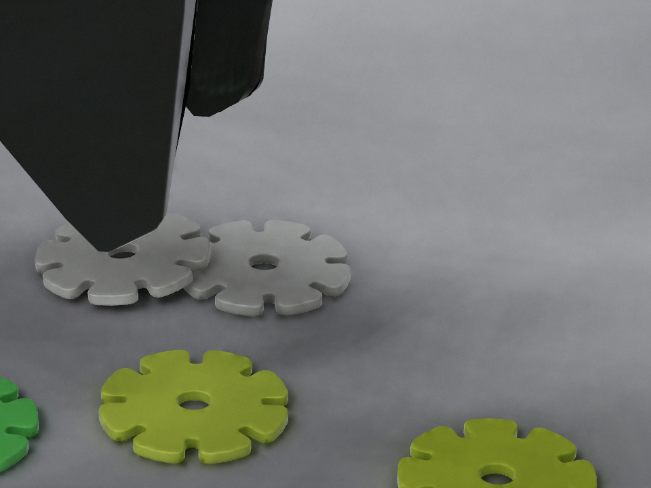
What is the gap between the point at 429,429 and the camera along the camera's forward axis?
0.414 metres

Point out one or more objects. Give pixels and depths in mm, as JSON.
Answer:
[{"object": "yellow snowflake block", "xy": [126, 417], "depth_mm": 410}, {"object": "white snowflake block", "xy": [236, 284], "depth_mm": 448}]

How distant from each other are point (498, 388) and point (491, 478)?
0.089 feet

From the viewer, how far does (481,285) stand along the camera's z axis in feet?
1.494

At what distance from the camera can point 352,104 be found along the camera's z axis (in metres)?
0.519

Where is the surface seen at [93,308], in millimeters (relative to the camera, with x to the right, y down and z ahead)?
(-42, 12, 445)

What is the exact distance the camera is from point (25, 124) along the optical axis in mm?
362

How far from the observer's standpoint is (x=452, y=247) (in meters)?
0.467

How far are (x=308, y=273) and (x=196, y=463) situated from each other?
0.197 feet

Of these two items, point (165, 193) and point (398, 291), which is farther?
point (398, 291)

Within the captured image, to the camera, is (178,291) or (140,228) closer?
(140,228)

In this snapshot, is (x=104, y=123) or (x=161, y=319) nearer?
(x=104, y=123)

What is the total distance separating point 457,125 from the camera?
1.678 feet

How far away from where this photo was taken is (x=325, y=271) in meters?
0.453

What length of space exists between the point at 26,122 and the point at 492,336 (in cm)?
11.3

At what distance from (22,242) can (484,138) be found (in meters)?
0.101

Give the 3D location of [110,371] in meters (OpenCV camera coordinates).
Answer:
(-0.037, 0.022, 0.427)

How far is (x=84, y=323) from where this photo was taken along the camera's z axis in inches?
17.32
